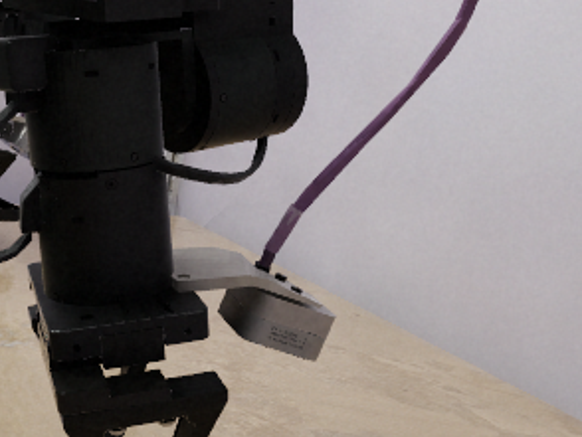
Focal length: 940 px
> From where this photo was taken, how far away is pixel (491, 267)?
About 89.7 centimeters.
> Give the depth of pixel (390, 352) relative to the camera.
About 88.3 centimeters.
> Is pixel (305, 133) or is pixel (145, 101) the farther one from the camera?
Pixel (305, 133).
> Estimate how far from the lens pixel (293, 210) is.
About 45.9 centimeters.
